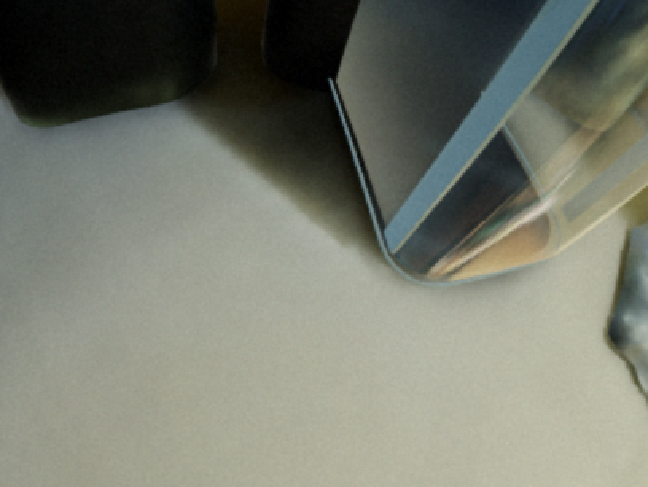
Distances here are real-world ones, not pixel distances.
The straight-line distance between the spot at (131, 360) and the spot at (354, 479) is 64 mm.
When the spot at (160, 191) and the spot at (354, 479) are compared by distance to the camera, the closer is the spot at (354, 479).
From where the picture was taken, the spot at (131, 360) is about 82 mm away.
Measured in 3D, the distance from the spot at (324, 177) to the spot at (599, 241) is 131 mm.
Going straight from the spot at (639, 322) to the spot at (545, 288) covers 52 mm.
The spot at (324, 177) appears at a camera distance of 121 mm.
